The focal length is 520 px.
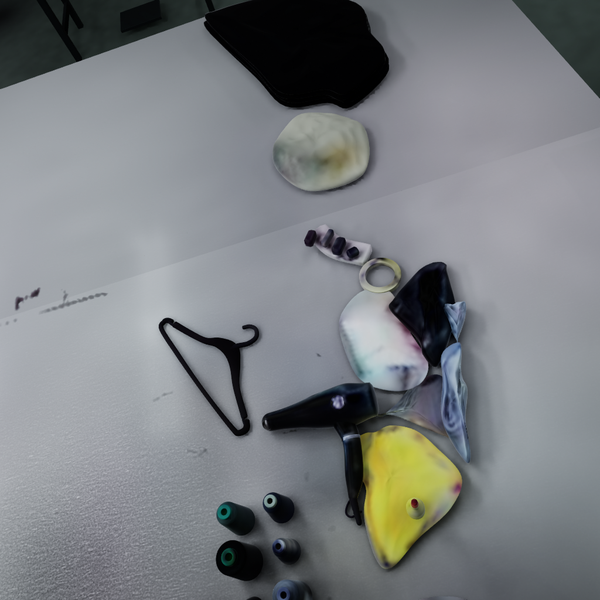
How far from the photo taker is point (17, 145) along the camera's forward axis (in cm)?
194.4

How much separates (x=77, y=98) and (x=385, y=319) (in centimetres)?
157.7

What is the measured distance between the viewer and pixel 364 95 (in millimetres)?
1630

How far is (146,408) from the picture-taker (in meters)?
1.242

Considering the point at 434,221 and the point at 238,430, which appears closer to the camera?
the point at 238,430

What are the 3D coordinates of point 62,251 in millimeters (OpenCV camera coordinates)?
(-729, -149, 1589)

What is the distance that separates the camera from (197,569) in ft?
3.380

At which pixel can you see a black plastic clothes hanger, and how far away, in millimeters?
(222, 345), 1275 millimeters

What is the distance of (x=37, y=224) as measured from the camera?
1.682m

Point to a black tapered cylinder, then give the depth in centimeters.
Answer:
[229,564], 91.5 centimeters

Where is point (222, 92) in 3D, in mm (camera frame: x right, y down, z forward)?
(-273, -735, 1830)

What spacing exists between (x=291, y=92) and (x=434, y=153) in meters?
0.514

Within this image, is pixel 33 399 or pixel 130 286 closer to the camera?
pixel 33 399

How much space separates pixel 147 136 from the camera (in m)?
1.793

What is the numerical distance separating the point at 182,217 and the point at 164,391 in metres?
0.556

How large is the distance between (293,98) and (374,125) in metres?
0.288

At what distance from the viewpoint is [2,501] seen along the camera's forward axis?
1.200 m

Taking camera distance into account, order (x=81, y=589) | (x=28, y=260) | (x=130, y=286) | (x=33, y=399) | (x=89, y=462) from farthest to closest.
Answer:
(x=28, y=260) → (x=130, y=286) → (x=33, y=399) → (x=89, y=462) → (x=81, y=589)

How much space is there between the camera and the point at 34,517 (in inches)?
45.80
